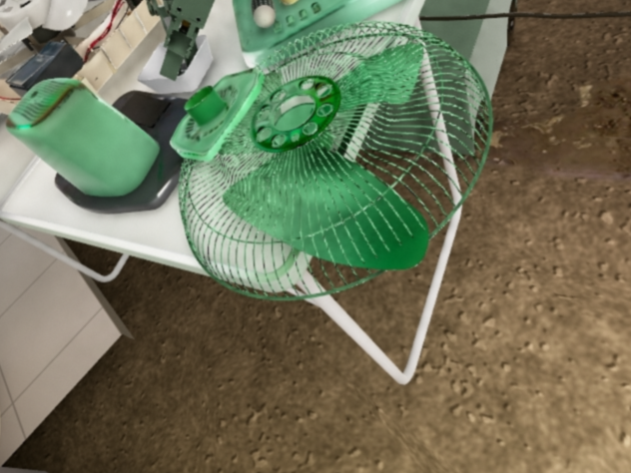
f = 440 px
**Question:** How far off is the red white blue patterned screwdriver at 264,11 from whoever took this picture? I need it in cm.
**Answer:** 59.5 cm.

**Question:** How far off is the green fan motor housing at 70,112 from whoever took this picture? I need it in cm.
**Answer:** 49.0 cm.

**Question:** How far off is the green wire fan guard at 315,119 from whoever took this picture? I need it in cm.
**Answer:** 42.7 cm.

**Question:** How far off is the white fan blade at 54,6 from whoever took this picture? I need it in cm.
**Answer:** 75.2 cm.

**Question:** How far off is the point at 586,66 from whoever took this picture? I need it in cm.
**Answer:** 125.6 cm.

